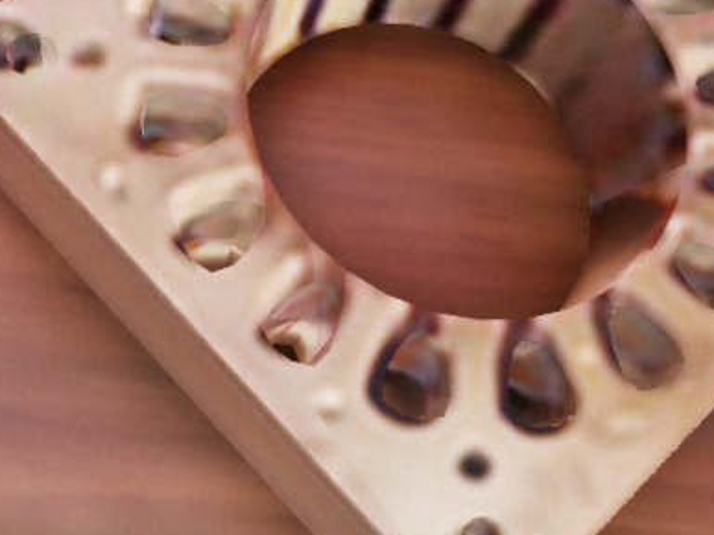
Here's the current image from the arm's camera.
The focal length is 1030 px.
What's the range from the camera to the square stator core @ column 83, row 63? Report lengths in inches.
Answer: Close to 3.9 in.
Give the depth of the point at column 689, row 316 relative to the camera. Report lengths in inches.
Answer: I'd estimate 4.1 in.
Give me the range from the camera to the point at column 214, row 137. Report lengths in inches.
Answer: Maybe 4.2 in.
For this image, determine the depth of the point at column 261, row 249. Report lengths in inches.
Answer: It's about 3.8 in away.
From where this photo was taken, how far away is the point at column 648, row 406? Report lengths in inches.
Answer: Its depth is about 3.9 in.
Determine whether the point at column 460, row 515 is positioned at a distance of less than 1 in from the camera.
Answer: No
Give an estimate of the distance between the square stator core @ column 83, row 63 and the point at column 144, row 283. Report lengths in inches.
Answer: ~0.9 in
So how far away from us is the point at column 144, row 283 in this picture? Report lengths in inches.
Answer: 3.7 in from the camera.
